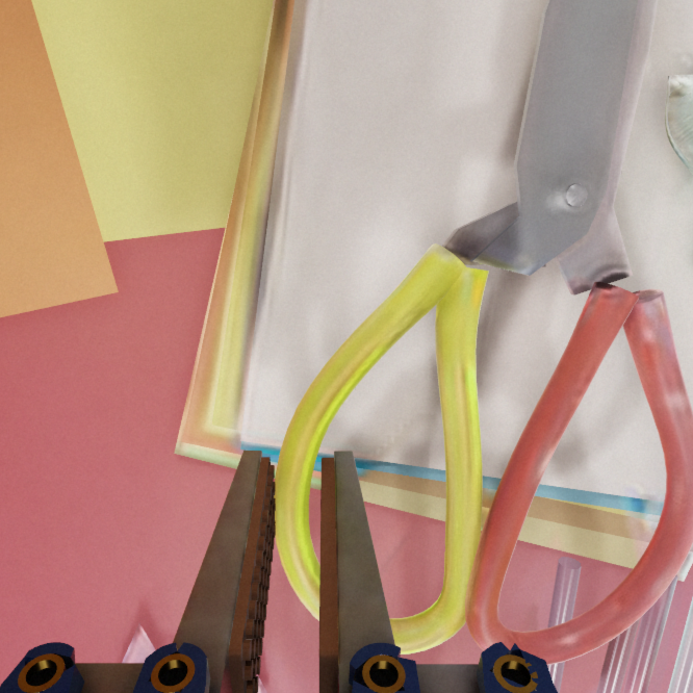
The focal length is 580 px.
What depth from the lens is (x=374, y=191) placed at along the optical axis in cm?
16.2

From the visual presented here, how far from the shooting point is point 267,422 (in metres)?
0.176

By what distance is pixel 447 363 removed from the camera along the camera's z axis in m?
0.138

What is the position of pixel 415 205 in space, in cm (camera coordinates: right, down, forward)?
(1.9, -3.9, 16.3)

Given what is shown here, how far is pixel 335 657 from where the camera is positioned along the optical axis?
89 mm

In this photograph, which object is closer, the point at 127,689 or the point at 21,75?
the point at 127,689

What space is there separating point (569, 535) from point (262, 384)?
0.375 feet

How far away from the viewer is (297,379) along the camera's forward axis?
0.568 feet

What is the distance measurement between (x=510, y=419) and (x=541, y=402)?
39 mm

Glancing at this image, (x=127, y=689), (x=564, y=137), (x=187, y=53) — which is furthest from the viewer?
(x=187, y=53)

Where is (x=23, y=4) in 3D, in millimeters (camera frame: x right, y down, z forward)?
(-83, -87, 148)

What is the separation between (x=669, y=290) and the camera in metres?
0.174

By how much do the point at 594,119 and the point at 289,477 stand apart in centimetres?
10.7

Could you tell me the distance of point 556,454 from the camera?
0.604ft

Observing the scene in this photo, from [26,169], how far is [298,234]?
0.250 ft

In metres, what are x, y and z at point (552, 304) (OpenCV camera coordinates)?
(0.060, -0.012, 0.172)

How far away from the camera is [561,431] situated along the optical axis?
141 mm

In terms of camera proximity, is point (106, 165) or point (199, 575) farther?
point (106, 165)

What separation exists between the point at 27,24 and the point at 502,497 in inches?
6.71

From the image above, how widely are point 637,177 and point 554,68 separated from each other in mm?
51

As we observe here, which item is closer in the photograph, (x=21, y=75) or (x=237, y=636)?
(x=237, y=636)

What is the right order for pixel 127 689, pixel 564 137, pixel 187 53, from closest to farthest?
pixel 127 689
pixel 564 137
pixel 187 53

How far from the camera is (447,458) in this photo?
0.145 meters
